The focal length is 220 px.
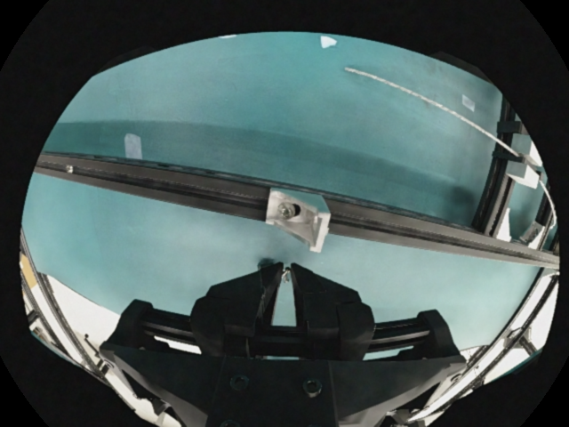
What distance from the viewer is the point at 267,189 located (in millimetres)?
113

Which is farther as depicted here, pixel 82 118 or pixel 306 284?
pixel 82 118

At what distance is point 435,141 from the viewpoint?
5.29 inches

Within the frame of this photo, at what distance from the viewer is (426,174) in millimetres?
144

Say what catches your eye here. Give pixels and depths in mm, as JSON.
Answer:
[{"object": "small metal fitting", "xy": [303, 229], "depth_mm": 109}]

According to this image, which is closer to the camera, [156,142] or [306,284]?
[306,284]

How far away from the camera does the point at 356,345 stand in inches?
2.64

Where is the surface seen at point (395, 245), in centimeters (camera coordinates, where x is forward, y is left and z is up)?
(16.5, -9.2, -2.7)

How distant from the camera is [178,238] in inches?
6.60

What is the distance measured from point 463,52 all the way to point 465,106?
0.19 meters

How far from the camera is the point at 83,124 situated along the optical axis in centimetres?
13.3

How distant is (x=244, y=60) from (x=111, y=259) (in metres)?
0.23

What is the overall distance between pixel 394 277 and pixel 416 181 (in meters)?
0.09

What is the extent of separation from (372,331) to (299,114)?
129mm

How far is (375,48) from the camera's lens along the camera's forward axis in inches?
4.48

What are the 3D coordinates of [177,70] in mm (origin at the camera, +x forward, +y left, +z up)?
(122, 78, 104)

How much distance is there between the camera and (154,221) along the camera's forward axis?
6.42 inches

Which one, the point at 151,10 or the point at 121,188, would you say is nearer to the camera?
the point at 151,10
